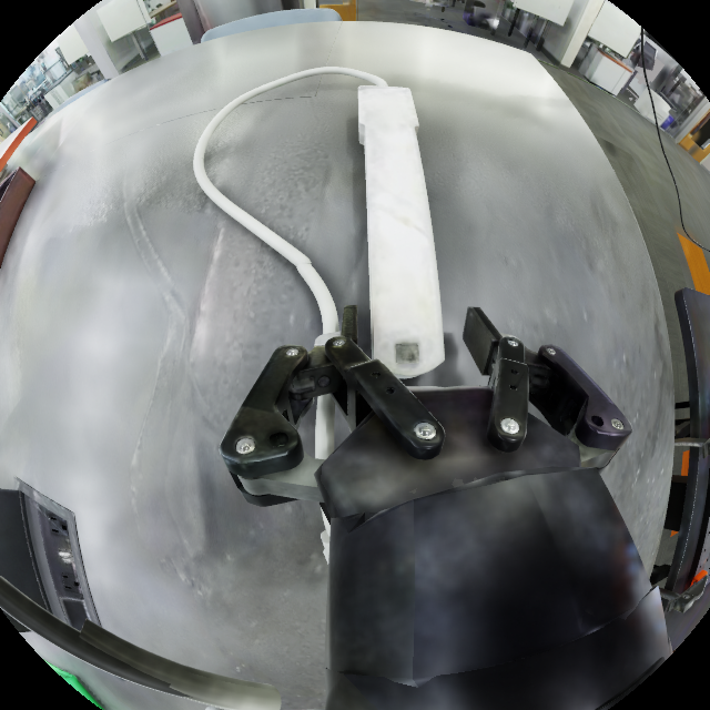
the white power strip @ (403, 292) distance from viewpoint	16 centimeters
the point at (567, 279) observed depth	20 centimeters
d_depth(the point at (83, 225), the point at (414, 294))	5 centimeters
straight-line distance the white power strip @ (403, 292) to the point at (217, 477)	16 centimeters
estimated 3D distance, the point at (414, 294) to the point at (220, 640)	29 centimeters
